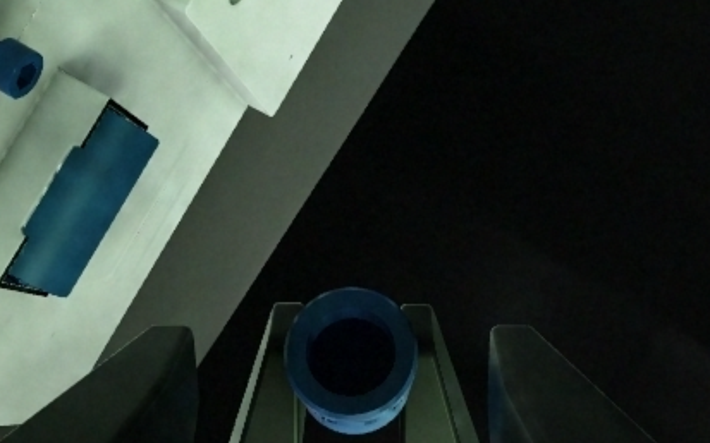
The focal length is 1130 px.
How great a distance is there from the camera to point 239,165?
58.6 cm

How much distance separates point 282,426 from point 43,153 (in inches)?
9.01

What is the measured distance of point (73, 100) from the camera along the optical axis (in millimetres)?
346

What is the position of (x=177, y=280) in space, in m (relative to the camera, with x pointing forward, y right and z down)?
(0.590, -0.091, 0.031)

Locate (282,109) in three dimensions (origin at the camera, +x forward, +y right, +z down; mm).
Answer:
(603, -38, -60)

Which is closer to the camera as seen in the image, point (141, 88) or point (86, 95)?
point (86, 95)

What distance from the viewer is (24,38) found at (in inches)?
12.71

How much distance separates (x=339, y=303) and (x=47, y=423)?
37 millimetres

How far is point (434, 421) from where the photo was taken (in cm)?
13.6

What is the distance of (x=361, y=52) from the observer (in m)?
0.691

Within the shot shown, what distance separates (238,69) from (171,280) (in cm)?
16.5

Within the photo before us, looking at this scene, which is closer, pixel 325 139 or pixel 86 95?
pixel 86 95

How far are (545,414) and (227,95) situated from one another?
16.28 inches

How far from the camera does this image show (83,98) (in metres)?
0.345

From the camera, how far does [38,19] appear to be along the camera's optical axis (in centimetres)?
32.4

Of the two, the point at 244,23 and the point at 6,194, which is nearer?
the point at 6,194

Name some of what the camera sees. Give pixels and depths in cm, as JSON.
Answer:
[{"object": "large blue cylinder", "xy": [61, 251], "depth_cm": 34.7}]

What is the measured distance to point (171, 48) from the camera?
41.7 cm
